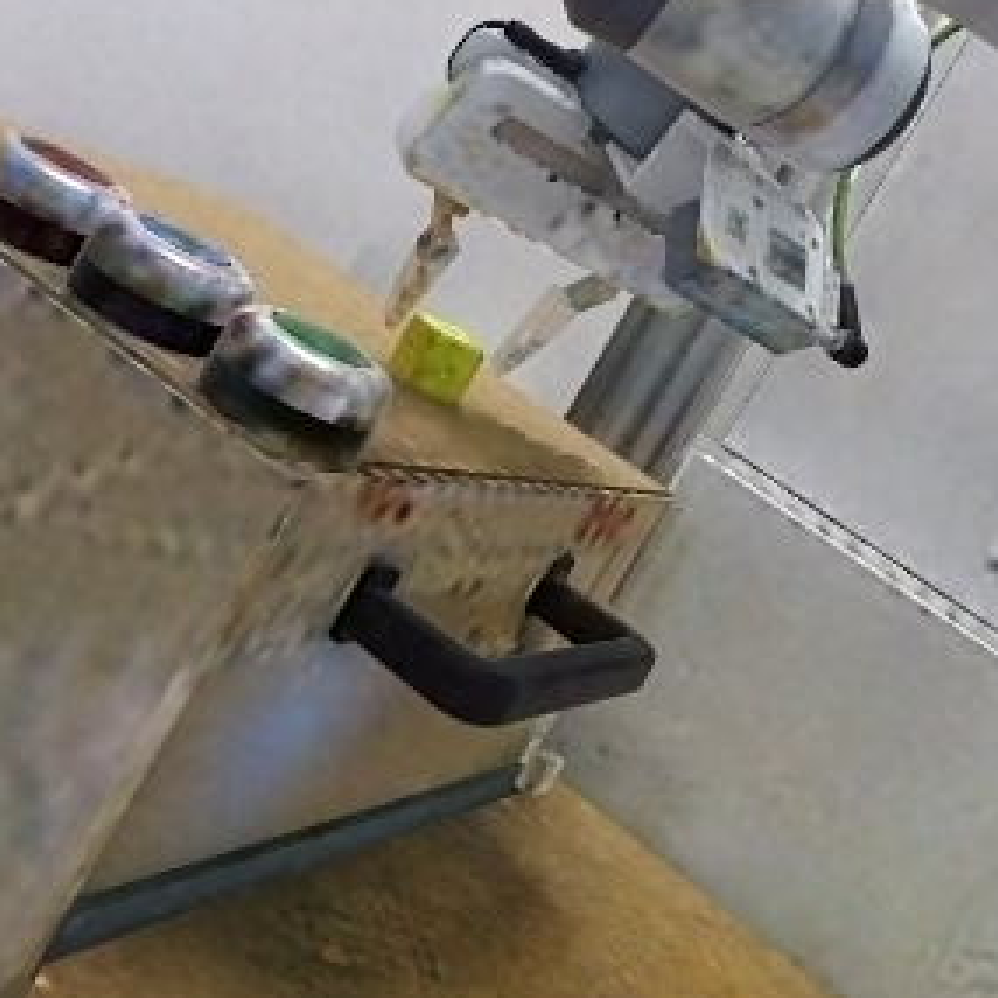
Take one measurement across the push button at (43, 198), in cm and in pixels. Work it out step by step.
Physical size: about 3.8 cm
Endpoints: (19, 247), (59, 168)
Size in pixels = sqrt((59 - 19)^2 + (247 - 168)^2) = 89 px
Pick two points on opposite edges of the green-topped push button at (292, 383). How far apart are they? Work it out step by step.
Physical size: about 7.0 cm
Endpoints: (213, 344), (377, 425)
Size in pixels = sqrt((377 - 213)^2 + (425 - 344)^2) = 183 px
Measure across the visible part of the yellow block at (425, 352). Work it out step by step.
Physical size: about 4.7 cm
Endpoints: (399, 338), (472, 379)
Size in pixels = sqrt((472 - 399)^2 + (379 - 338)^2) = 84 px
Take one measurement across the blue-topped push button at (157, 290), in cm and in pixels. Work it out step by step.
Physical size: about 3.9 cm
Endpoints: (135, 335), (179, 248)
Size in pixels = sqrt((179 - 135)^2 + (335 - 248)^2) = 97 px
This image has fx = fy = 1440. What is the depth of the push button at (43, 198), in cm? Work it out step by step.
Depth = focal length * physical size / size in pixels = 1440 * 3.8 / 89 = 61.5 cm
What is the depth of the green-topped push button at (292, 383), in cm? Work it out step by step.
Depth = focal length * physical size / size in pixels = 1440 * 7.0 / 183 = 55.1 cm
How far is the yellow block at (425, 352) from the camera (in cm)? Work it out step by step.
Depth = focal length * physical size / size in pixels = 1440 * 4.7 / 84 = 80.6 cm
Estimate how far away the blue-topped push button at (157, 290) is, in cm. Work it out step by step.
Depth = focal length * physical size / size in pixels = 1440 * 3.9 / 97 = 57.9 cm
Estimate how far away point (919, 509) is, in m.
0.927
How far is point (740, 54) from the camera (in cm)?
59.7
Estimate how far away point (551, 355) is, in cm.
144.6
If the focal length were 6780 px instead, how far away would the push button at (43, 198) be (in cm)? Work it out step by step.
Depth = focal length * physical size / size in pixels = 6780 * 3.8 / 89 = 289.5 cm
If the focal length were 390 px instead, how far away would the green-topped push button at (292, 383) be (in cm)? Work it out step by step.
Depth = focal length * physical size / size in pixels = 390 * 7.0 / 183 = 14.9 cm
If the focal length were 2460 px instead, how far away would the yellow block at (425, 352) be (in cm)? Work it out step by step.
Depth = focal length * physical size / size in pixels = 2460 * 4.7 / 84 = 137.6 cm
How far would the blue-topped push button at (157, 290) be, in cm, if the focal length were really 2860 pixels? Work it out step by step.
Depth = focal length * physical size / size in pixels = 2860 * 3.9 / 97 = 115.0 cm
